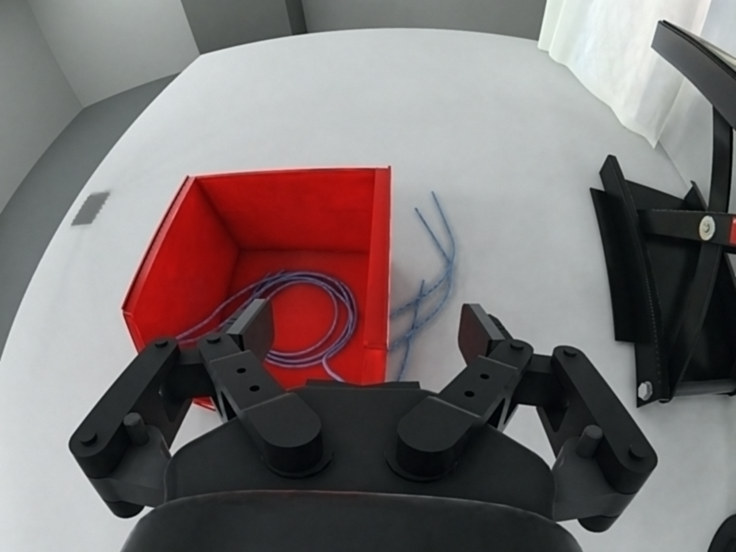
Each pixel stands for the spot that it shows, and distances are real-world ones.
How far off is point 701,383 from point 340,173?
1.598 feet

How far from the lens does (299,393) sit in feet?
0.27

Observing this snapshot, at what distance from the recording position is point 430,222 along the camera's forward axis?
42.9 cm

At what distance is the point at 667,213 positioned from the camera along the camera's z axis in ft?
0.95

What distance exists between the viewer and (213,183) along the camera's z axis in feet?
1.07

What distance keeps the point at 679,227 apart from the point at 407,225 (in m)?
0.35

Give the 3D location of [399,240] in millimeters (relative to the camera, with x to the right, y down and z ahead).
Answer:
(39, -45, 417)

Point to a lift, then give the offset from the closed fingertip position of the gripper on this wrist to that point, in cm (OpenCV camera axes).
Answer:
(692, 265), offset (51.2, -3.4, 19.7)

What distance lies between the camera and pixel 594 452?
0.06 m

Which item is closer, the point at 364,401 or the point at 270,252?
the point at 364,401

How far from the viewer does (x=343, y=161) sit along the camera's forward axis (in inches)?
19.95

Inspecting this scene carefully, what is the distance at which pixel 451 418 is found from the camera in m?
0.06

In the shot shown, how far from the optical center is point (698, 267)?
0.24 m

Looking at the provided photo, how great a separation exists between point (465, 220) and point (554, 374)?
356 millimetres

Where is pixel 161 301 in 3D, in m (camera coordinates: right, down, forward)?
(-0.192, 0.023, 0.269)

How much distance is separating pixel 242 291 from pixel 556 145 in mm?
565

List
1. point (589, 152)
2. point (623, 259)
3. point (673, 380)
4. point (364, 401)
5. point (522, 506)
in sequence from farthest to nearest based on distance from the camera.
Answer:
point (589, 152) → point (623, 259) → point (673, 380) → point (364, 401) → point (522, 506)

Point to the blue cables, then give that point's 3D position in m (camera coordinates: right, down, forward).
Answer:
(202, 324), at (-0.166, 0.049, 0.306)

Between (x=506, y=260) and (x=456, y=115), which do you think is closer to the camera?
(x=506, y=260)
